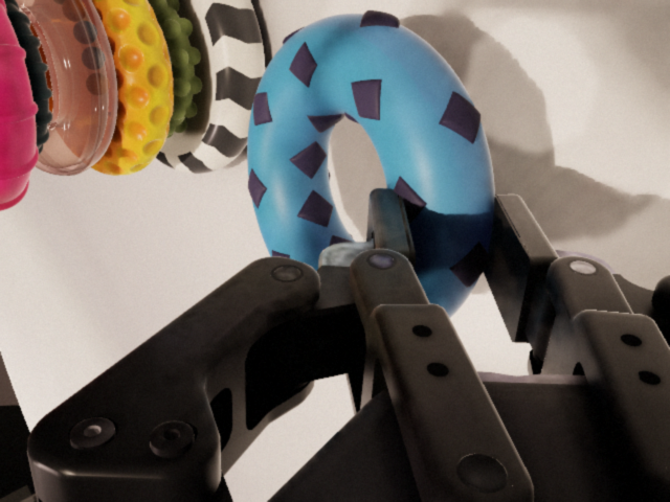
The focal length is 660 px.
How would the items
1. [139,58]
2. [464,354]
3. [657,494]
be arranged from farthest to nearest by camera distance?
1. [139,58]
2. [464,354]
3. [657,494]

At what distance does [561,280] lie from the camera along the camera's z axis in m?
0.122

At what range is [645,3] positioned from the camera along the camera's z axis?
172mm

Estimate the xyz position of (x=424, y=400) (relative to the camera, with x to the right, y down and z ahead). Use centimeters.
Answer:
(1.1, 1.9, 8.5)

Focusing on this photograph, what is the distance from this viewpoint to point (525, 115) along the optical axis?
20.6cm

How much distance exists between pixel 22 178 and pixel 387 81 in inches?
5.55

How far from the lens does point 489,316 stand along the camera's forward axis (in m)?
0.240

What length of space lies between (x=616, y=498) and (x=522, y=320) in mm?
63

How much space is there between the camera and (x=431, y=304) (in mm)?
105

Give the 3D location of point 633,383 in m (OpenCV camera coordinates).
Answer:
(0.040, 0.018, 0.089)

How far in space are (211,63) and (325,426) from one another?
184mm

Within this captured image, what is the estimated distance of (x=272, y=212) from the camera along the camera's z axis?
0.214m

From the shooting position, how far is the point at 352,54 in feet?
0.544

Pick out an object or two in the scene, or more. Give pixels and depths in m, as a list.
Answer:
- blue ring (429, 96): 0.156 m

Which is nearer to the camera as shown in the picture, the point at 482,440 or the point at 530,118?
the point at 482,440

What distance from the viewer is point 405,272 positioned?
12.2cm

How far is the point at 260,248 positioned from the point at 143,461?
0.253m

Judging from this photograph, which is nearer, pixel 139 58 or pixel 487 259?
pixel 487 259
